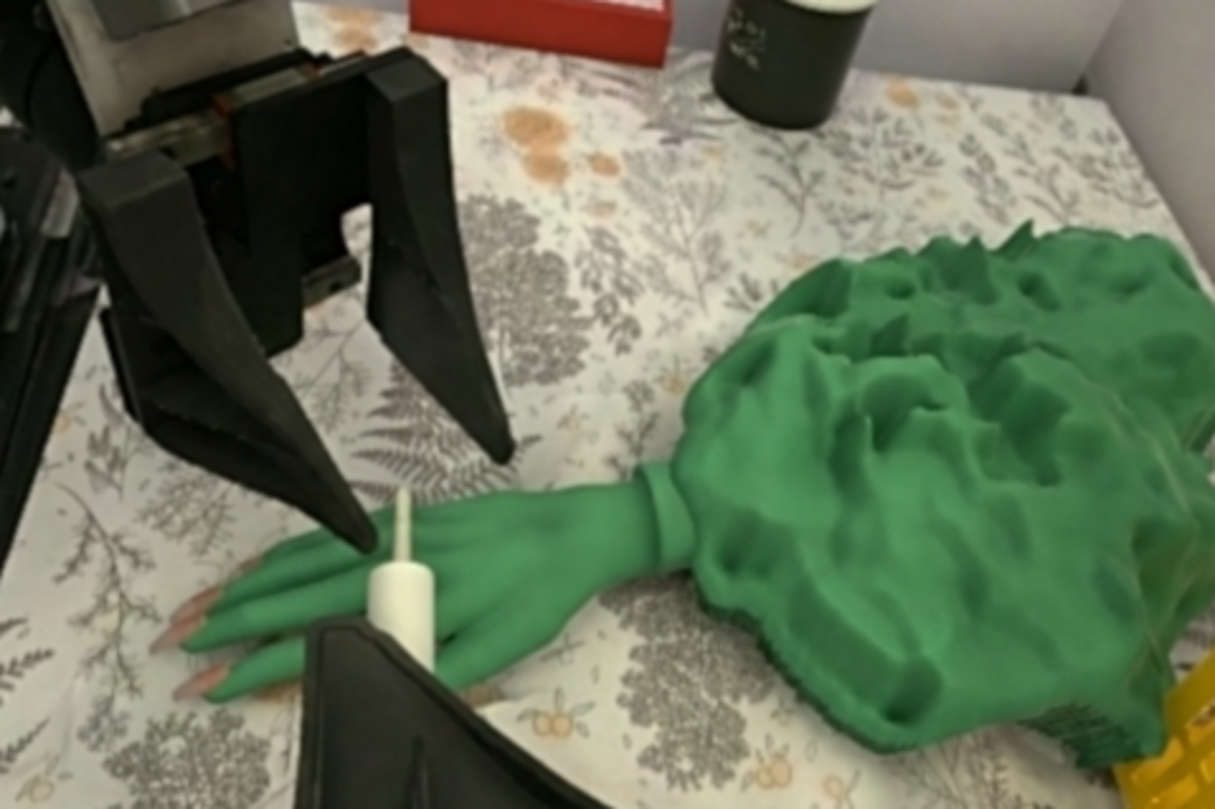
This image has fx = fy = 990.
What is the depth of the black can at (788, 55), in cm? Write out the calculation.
Real span ≈ 9.8 cm
Edges: (717, 34), (849, 74)
Span in pixels = √((849 - 717)² + (74 - 34)²) = 138 px
Depth = focal length · real span / span in pixels = 990 · 9.8 / 138 = 70.3 cm
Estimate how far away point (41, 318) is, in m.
0.501
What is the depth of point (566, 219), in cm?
61.3
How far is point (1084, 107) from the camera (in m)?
0.819
